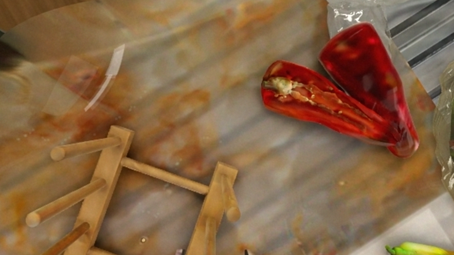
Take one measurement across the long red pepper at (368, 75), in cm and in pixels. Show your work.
True size ≈ 13.5 cm
Edges: (338, 32), (417, 146)
Size in the image = √((417 − 338)² + (146 − 32)²) = 139 px
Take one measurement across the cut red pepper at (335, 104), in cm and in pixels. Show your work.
True size ≈ 12.1 cm
Edges: (262, 80), (387, 122)
Size in the image = √((387 − 262)² + (122 − 80)²) = 132 px
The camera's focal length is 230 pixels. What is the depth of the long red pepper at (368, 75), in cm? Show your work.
Distance = focal length × true size ÷ size in the image = 230 × 13.5 ÷ 139 = 22.3 cm
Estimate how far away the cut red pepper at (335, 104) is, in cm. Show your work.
Distance = focal length × true size ÷ size in the image = 230 × 12.1 ÷ 132 = 21.1 cm
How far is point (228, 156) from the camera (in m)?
0.25
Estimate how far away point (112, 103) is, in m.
0.24
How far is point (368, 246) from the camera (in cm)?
24.4
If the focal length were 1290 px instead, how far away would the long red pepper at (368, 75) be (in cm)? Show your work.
Distance = focal length × true size ÷ size in the image = 1290 × 13.5 ÷ 139 = 125.3 cm
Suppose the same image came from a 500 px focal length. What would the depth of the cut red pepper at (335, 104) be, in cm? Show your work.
Distance = focal length × true size ÷ size in the image = 500 × 12.1 ÷ 132 = 45.8 cm
